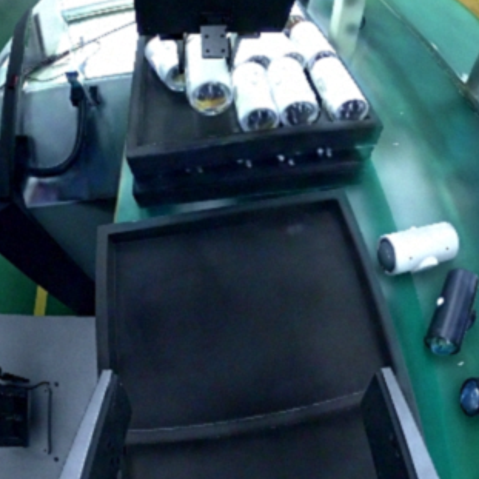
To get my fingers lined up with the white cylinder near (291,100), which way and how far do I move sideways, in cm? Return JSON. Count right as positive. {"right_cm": 6.2}
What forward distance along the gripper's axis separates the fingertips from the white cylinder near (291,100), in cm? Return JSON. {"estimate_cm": 35.3}
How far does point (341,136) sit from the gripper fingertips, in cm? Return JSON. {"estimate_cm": 38.1}
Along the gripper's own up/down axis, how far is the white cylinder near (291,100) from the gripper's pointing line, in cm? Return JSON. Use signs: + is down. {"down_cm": -5.1}
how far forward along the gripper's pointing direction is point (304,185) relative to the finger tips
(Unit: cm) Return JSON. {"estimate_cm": 38.7}
